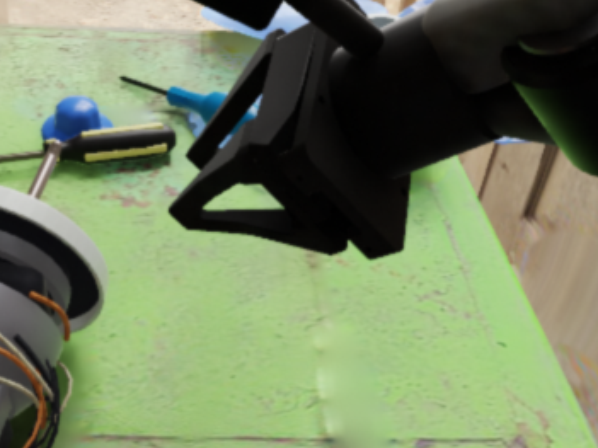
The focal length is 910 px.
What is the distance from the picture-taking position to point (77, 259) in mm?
477

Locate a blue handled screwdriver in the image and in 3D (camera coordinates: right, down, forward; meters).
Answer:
[178, 94], at (-0.096, -0.103, 0.718)

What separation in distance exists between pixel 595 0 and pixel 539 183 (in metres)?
1.109

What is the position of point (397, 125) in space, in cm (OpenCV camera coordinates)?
(3.6, -3.6, 33.6)

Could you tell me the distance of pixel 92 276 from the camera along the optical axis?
0.487 m

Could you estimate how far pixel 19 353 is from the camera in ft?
1.369

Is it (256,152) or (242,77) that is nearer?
(256,152)

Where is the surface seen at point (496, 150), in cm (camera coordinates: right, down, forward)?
(30.8, -11.5, 145.9)

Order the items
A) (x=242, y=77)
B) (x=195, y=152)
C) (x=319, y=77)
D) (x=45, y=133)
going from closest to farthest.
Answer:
(x=319, y=77), (x=242, y=77), (x=195, y=152), (x=45, y=133)

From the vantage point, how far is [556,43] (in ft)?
0.908

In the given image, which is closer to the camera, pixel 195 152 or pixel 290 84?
pixel 290 84

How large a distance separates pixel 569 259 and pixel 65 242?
0.976 m

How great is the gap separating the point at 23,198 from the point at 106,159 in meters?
0.213

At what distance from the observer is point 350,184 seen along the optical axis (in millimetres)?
339

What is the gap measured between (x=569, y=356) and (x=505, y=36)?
1.089 m

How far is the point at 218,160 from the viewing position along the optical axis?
1.197 ft

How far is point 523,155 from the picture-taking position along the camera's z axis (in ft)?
4.509

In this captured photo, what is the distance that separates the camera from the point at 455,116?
1.075 feet
